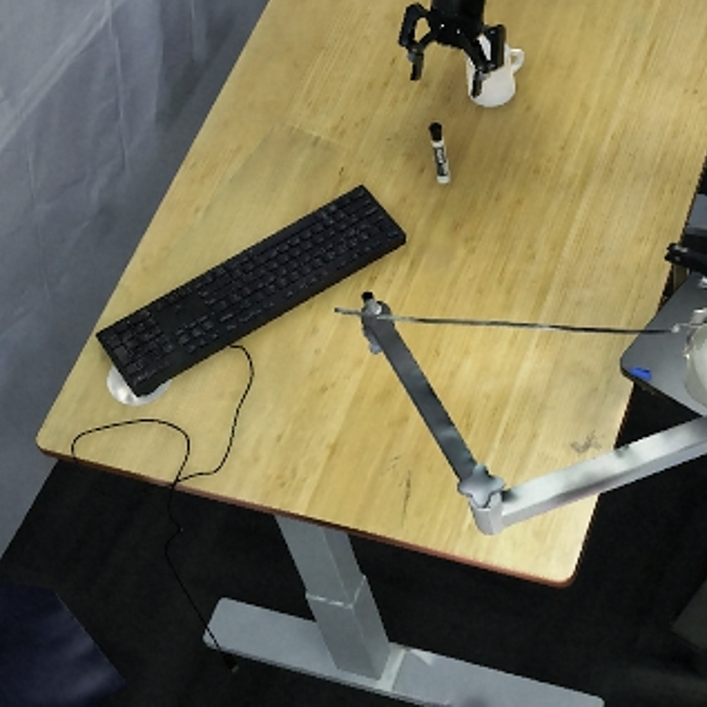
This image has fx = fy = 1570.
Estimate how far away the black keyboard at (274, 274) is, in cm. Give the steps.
True size ≈ 43.7 cm
Opposite edges: (116, 366), (385, 211)
Size in the image = sqrt((385 - 116)^2 + (366 - 211)^2) = 310 px
Distance = focal length * true size / size in the image = 1570 * 43.7 / 310 = 221.3 cm
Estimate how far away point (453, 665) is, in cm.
265.3
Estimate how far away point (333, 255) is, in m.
2.236
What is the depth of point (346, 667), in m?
2.641
